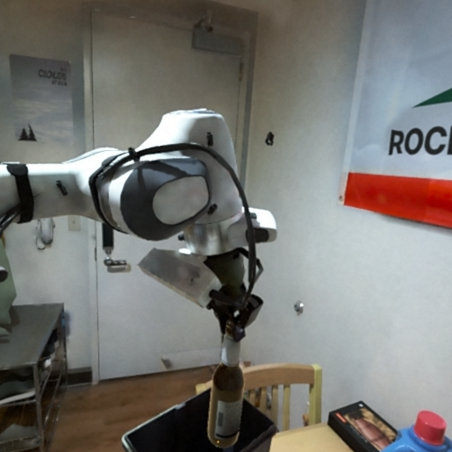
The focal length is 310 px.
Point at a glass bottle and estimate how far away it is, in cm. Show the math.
Location: (223, 422)
Edges: (212, 382), (243, 386)
Apparent span = sqrt((243 - 212)^2 + (386 - 382)^2) = 31 px
Physical span: about 5.4 cm
Depth = focal length * physical span / apparent span = 310 * 5.4 / 31 = 54.0 cm
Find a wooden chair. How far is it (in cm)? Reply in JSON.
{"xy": [263, 377], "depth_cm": 108.8}
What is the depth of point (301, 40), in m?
1.533
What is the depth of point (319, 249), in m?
1.392
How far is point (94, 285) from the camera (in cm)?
208.4
